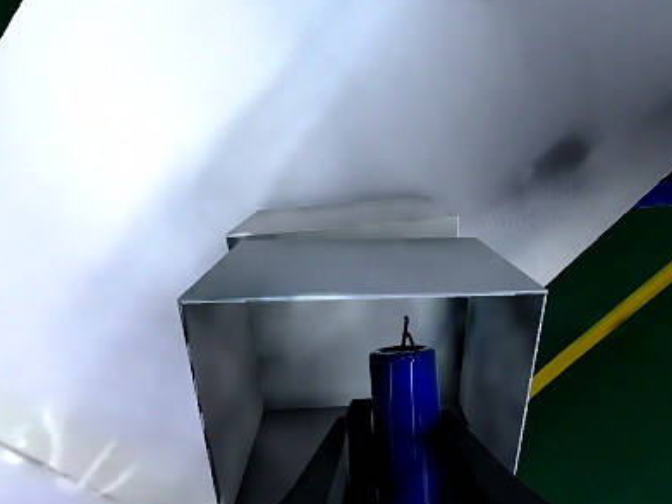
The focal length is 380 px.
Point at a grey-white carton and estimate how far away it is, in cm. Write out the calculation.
Location: (401, 217)
Endpoints: (232, 229), (458, 215)
Apparent size = √((458 − 232)² + (229 − 215)²) = 226 px
Real size ≈ 10.4 cm
Distance from the camera = focal length × real size ÷ apparent size = 380 × 10.4 ÷ 226 = 17.5 cm
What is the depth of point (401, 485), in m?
0.092
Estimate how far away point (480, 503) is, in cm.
6.6
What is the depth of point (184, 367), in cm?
25.3
